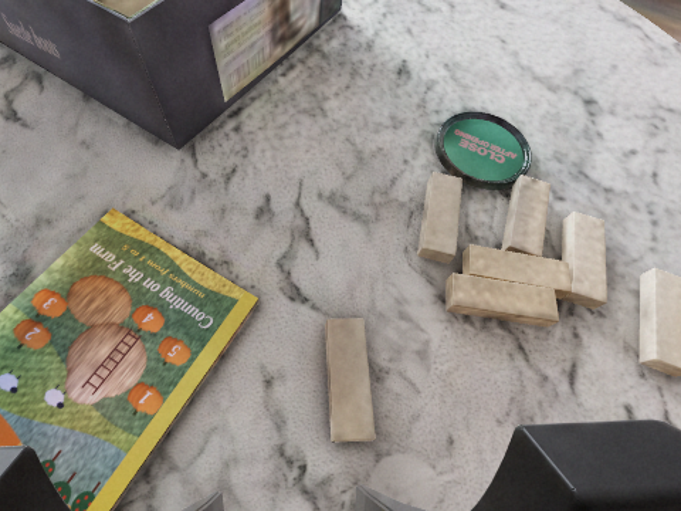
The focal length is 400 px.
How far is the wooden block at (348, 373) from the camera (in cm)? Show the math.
Actual span ≈ 7.5 cm
Endpoints: (345, 318), (353, 441)
Span in the image = √((353 - 345)² + (441 - 318)²) = 123 px
Distance from the camera = focal length × actual span / span in the image = 400 × 7.5 / 123 = 24.4 cm
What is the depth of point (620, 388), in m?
0.278
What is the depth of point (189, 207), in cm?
32.2
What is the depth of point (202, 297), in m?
0.280
